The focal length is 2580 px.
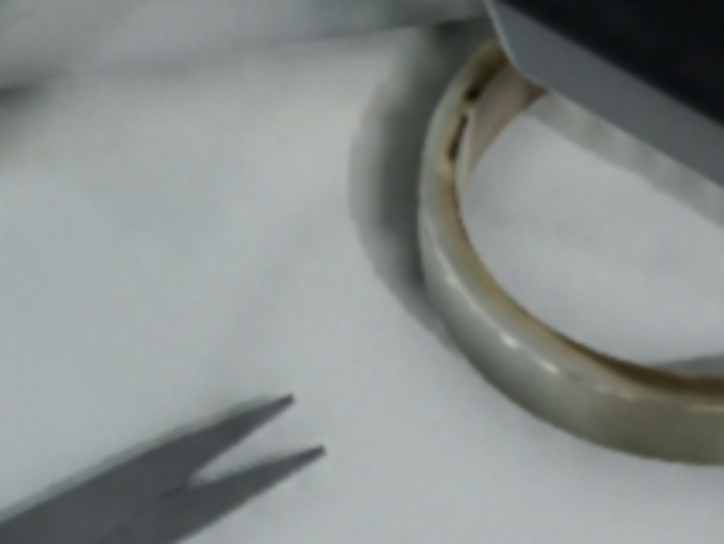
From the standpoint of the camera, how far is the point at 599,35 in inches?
8.50

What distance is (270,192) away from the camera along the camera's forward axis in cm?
41.5

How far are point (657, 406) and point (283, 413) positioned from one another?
58mm

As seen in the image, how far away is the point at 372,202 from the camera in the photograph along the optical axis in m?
0.413

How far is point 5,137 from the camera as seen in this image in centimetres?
42.4

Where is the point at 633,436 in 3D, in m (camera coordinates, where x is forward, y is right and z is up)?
(0.377, 0.040, -0.024)

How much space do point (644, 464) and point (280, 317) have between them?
0.061 metres

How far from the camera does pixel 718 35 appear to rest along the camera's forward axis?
212mm

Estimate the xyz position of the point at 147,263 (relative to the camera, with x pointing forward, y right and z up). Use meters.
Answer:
(0.408, -0.034, 0.001)

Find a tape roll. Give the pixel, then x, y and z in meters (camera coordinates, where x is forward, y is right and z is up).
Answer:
[684, 409], at (0.368, 0.046, -0.020)

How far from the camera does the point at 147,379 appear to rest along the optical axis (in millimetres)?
395

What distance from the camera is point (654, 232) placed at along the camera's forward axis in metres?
0.406

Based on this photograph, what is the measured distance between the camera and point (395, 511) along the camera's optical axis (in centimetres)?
38.0
